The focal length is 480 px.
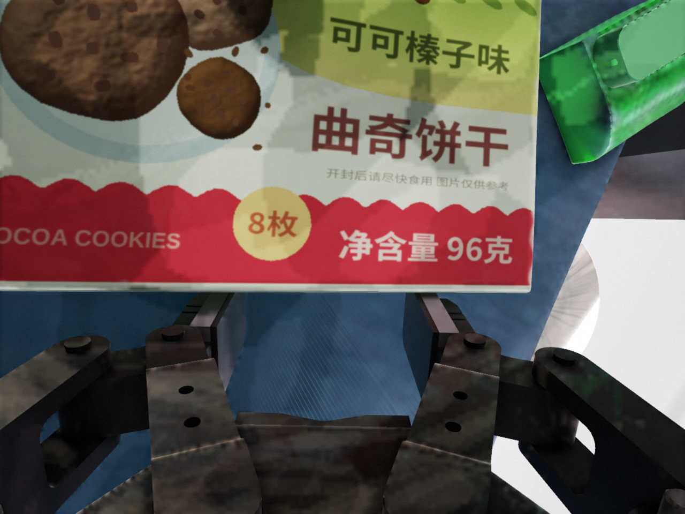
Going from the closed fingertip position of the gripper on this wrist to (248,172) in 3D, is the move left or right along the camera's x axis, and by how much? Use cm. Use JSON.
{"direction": "left", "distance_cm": 1.9}

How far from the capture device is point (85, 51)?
110 millimetres

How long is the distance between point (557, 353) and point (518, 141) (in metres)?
0.07

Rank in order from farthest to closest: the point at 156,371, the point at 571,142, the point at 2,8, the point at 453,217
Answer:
1. the point at 571,142
2. the point at 453,217
3. the point at 2,8
4. the point at 156,371

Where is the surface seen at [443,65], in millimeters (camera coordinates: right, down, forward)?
(29, -55, 137)

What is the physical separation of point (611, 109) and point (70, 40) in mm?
234

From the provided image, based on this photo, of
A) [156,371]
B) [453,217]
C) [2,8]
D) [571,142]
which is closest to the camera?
[156,371]

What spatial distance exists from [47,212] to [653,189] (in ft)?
1.92

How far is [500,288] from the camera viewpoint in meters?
0.14

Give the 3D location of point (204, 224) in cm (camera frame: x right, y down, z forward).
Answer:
(-3.4, -0.8, 11.8)

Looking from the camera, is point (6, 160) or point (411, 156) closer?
point (6, 160)

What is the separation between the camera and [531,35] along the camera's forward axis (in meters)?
0.14

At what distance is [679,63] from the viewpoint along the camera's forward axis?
0.25m

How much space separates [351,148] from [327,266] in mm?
33

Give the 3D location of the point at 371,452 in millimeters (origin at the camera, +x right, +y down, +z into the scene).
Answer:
(5, 31, 76)

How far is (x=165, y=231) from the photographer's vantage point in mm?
115

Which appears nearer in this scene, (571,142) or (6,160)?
(6,160)

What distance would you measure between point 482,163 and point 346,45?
0.166ft

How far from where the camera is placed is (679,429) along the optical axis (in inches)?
3.29

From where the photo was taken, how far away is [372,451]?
7.7 cm

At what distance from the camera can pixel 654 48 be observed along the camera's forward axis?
22.3 centimetres

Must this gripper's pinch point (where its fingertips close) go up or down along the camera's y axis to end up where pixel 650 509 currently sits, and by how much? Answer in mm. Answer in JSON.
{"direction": "down", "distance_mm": 22}

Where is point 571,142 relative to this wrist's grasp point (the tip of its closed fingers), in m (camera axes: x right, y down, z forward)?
(0.132, -0.081, 0.114)

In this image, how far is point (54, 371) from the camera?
93mm

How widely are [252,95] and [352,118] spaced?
2.7 centimetres

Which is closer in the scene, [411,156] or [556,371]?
[556,371]

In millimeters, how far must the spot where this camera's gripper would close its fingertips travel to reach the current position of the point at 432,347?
43
